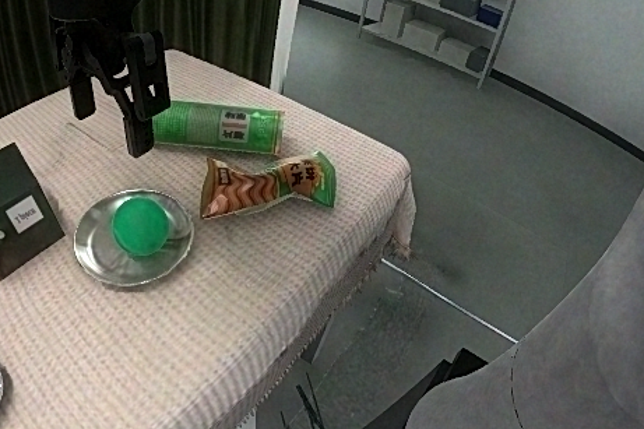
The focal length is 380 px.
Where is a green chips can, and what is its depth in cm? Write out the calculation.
Position in the image: (260, 125)
Endpoints: (213, 147), (217, 104)
Span in the image = √((217 - 213)² + (147 - 104)²) = 43 px
Real span ≈ 6.0 cm
Distance from the camera = focal length × real span / span in the image = 380 × 6.0 / 43 = 53.0 cm
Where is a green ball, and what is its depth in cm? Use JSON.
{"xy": [129, 224], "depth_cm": 33.5}
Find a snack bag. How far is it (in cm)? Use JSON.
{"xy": [308, 183], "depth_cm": 46.5}
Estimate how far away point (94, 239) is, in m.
0.377
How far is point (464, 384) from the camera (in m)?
0.238
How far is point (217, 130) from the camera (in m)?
0.498
